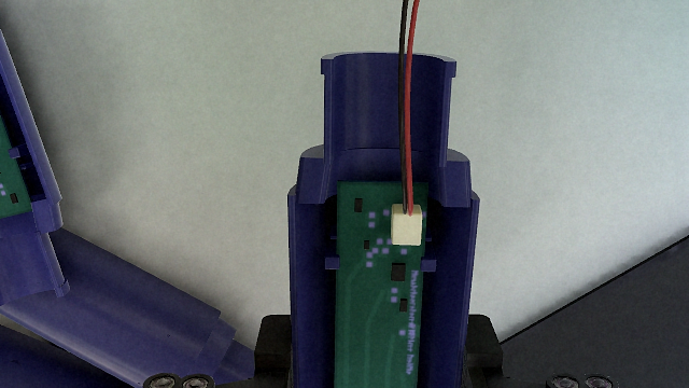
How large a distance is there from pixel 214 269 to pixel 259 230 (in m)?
0.022

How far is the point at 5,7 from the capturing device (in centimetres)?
22.4

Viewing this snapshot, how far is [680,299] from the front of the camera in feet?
0.802

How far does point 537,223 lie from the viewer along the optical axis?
24.1cm

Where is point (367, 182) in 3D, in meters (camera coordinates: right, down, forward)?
(0.005, -0.002, 0.153)

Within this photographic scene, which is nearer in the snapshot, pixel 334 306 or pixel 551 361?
pixel 334 306

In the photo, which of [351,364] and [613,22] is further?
[613,22]

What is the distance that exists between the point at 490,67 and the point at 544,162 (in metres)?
0.036

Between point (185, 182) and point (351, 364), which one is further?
point (185, 182)

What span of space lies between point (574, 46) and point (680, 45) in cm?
3.2

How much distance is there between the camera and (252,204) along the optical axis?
242 mm

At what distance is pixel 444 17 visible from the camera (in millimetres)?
221

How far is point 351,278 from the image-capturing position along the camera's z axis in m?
0.160

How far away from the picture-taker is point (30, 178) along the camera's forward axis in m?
0.227

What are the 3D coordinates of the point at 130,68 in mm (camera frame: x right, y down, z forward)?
(-67, -39, 229)

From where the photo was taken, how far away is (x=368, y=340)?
0.541 feet

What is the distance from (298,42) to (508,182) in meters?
0.080

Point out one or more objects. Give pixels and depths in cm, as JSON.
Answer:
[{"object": "circuit board shell", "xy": [366, 305], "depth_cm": 16.2}]
